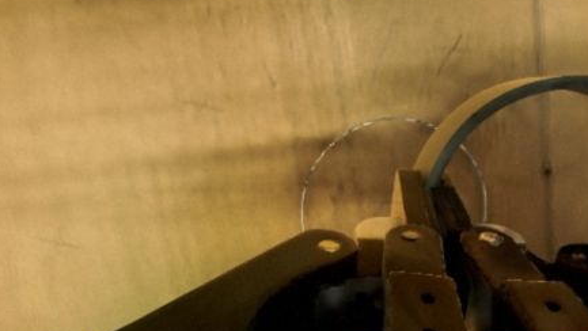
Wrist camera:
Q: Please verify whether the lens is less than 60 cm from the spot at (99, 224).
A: Yes.
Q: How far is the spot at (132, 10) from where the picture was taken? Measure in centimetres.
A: Approx. 23.8 cm.
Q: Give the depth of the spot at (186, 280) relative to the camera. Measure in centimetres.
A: Approx. 25.5 cm.
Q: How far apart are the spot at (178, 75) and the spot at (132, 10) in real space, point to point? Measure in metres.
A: Approx. 0.031 m.
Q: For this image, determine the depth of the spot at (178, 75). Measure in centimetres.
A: Approx. 24.2 cm.
